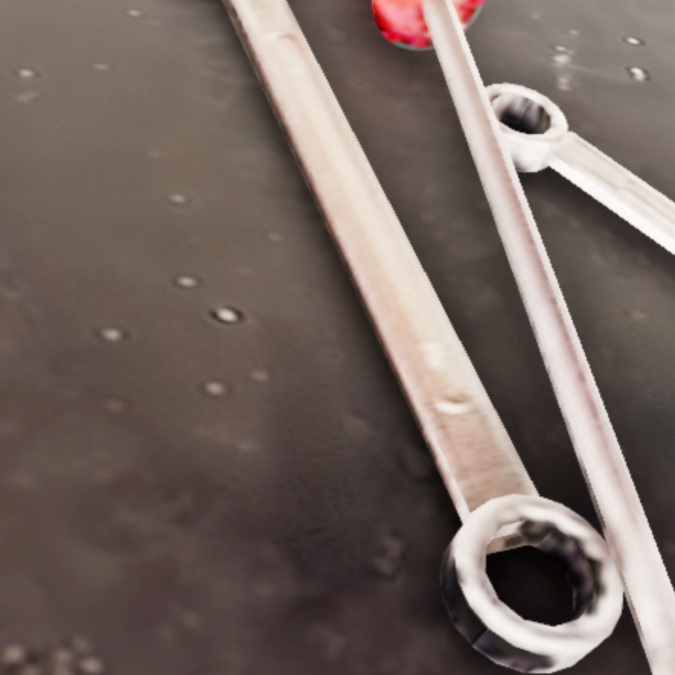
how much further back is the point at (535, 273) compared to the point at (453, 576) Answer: roughly 3.2cm
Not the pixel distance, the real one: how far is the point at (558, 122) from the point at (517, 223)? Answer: roughly 4.4cm
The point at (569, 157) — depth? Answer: roughly 19.5cm
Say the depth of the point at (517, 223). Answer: roughly 16.7cm
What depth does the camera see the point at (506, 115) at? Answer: roughly 20.7cm
